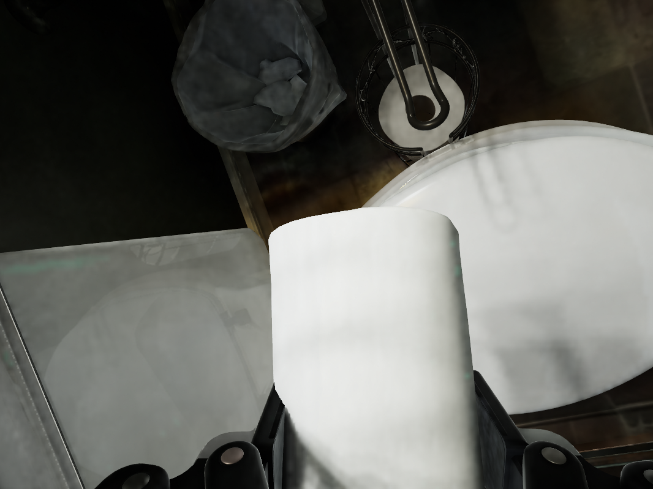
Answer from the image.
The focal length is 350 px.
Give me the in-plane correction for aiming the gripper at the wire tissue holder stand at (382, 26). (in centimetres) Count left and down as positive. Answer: -1.2, -17.8
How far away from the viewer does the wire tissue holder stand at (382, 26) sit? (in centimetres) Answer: 24.0
